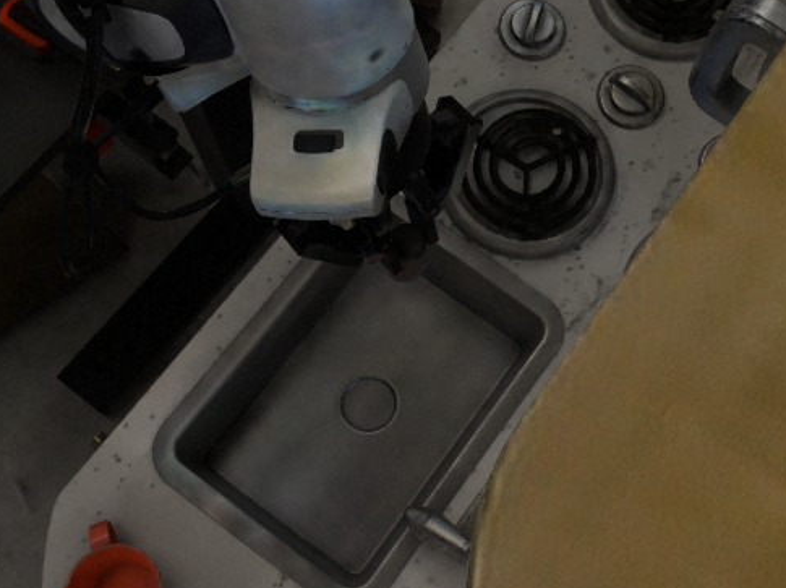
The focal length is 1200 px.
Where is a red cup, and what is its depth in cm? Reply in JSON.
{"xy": [117, 583], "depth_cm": 76.7}
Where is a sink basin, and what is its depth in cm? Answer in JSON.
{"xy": [436, 389], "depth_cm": 90.4}
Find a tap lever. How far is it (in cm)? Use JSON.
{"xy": [439, 527], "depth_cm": 77.0}
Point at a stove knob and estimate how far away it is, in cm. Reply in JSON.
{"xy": [537, 23], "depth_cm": 93.3}
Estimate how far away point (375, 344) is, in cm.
91.1
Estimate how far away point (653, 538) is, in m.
0.411
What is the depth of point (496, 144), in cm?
89.0
